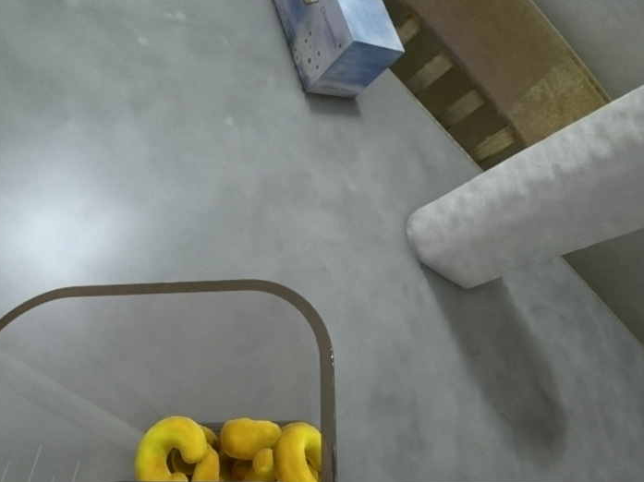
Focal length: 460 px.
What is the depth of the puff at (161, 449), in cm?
20.0
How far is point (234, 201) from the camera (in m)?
0.35
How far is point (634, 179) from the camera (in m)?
0.31
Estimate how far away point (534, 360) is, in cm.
46.7
